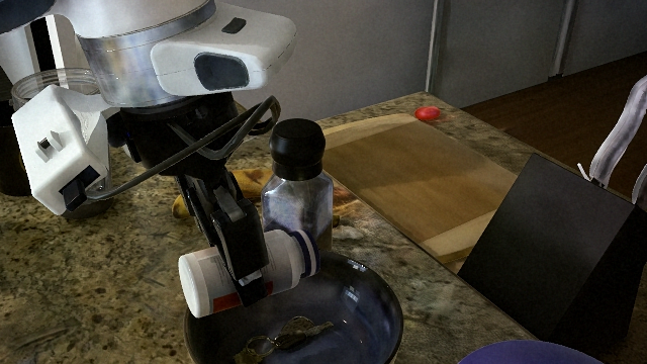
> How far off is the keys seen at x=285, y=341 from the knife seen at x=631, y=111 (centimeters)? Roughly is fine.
41 cm
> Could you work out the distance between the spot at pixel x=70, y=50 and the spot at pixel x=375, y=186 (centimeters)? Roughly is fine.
148 cm
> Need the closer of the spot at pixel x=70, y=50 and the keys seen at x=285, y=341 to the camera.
the keys seen at x=285, y=341
